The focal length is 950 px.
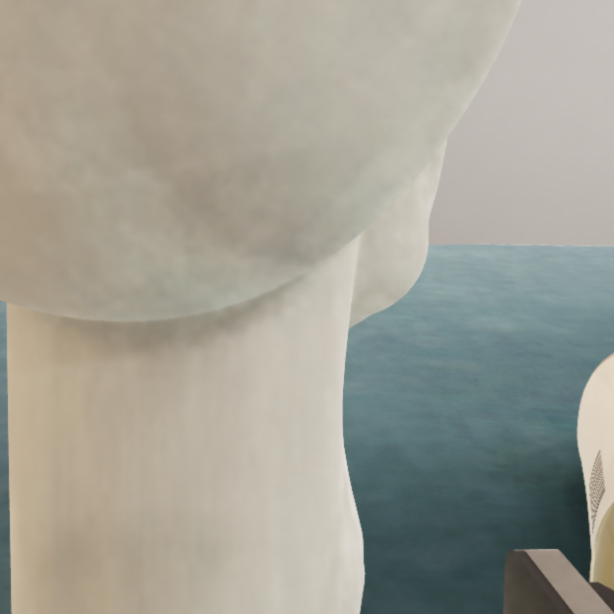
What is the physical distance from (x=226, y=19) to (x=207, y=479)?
0.298 ft

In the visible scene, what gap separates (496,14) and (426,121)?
0.02 metres

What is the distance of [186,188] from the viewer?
106 mm

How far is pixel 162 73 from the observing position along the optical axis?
0.310 feet

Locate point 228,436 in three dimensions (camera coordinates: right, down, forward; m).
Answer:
(-0.014, 0.022, 0.163)

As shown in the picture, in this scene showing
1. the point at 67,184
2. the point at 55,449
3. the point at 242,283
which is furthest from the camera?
the point at 55,449

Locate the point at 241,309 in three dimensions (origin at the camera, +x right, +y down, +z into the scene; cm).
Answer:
(-1.1, 0.1, 16.0)

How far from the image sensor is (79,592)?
0.548 ft

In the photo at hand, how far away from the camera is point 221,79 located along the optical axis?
0.10 m

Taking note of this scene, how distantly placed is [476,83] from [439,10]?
0.03 meters

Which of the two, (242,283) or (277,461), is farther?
(277,461)

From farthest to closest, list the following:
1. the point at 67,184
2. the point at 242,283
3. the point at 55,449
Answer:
the point at 55,449 > the point at 242,283 > the point at 67,184

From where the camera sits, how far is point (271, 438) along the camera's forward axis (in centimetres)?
16.8

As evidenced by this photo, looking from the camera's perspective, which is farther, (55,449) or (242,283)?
(55,449)

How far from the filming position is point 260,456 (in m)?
0.17

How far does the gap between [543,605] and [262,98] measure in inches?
2.99

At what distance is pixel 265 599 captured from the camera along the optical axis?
0.17 meters

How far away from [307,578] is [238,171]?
9.6 centimetres

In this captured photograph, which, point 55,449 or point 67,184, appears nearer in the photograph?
point 67,184

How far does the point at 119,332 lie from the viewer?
0.16 meters

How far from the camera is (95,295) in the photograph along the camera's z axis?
0.406ft

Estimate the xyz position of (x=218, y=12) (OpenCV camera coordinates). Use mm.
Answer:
(-9, -29, 93)

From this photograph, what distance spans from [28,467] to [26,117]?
95 millimetres
